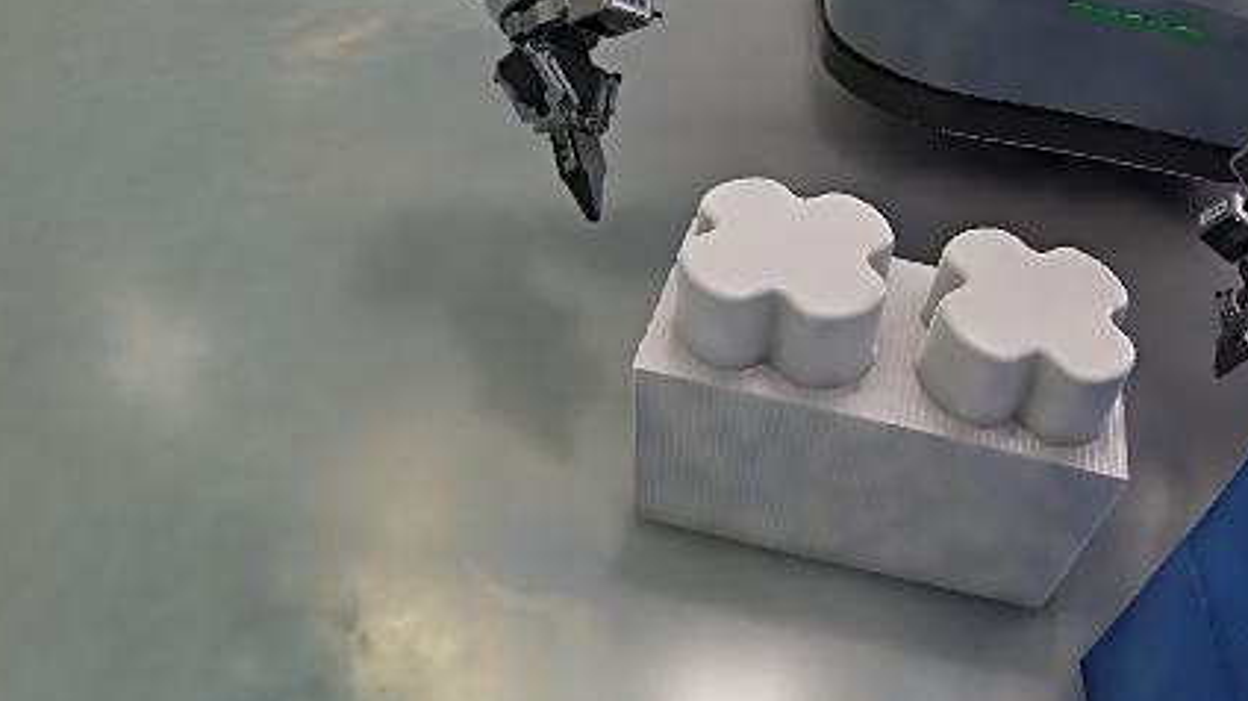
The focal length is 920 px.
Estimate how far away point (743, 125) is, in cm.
96.1
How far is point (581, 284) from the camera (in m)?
0.792
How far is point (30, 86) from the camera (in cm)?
108.8
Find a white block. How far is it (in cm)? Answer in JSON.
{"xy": [996, 387], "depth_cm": 47.7}
